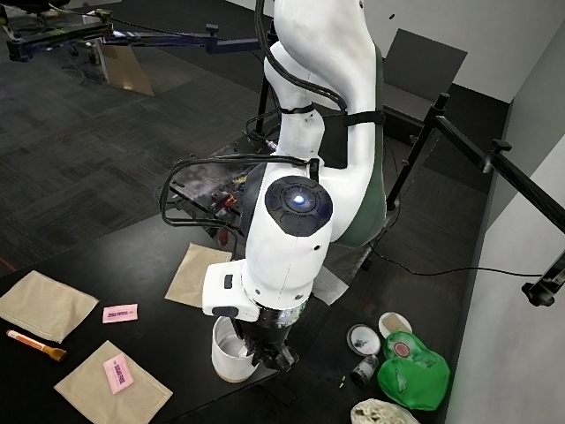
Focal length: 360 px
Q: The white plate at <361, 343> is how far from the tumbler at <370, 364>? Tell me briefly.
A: Just about 15.5 cm.
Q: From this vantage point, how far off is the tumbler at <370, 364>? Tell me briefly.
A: Maybe 171.4 cm.
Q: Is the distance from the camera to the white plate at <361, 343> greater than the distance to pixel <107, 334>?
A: Yep
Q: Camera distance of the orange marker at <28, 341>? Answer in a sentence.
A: The orange marker at <28, 341> sits about 63.9 cm away.
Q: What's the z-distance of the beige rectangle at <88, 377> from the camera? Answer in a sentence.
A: I'd estimate 62.3 cm.
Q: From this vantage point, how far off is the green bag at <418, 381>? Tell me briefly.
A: 160.5 cm from the camera.
